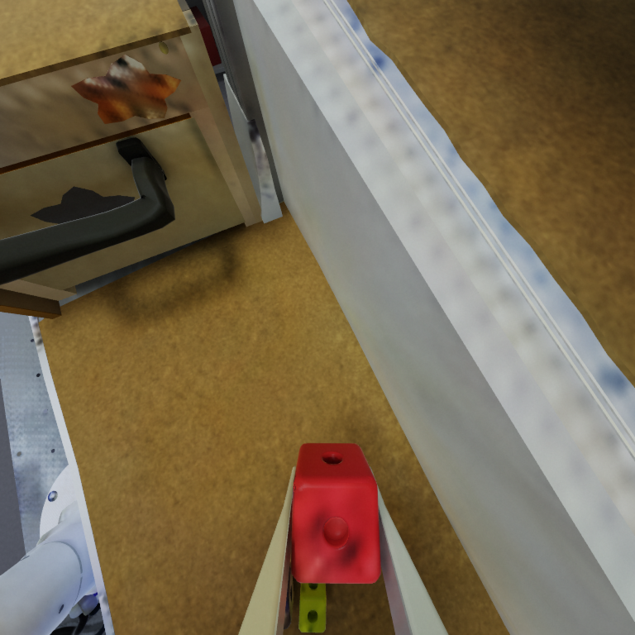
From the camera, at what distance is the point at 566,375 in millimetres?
88

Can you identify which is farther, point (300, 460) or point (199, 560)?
point (199, 560)

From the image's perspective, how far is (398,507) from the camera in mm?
283

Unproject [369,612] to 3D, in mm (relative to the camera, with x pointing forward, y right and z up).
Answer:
(259, 71, -404)

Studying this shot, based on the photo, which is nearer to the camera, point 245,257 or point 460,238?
point 460,238

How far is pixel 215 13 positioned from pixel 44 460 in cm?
88.9

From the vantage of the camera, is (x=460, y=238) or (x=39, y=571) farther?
(x=39, y=571)

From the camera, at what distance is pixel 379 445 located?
299mm

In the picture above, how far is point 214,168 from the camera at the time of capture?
10.01 inches

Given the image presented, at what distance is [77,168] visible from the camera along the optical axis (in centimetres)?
19.9

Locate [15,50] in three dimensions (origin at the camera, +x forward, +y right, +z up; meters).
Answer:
(0.142, -0.227, 0.201)

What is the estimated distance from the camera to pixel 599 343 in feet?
0.30

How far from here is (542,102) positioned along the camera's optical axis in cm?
11.6

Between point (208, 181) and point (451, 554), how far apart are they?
0.64 meters

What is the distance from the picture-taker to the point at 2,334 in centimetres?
51.4

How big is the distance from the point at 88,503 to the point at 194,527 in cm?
16.3

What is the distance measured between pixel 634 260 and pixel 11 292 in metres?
0.65
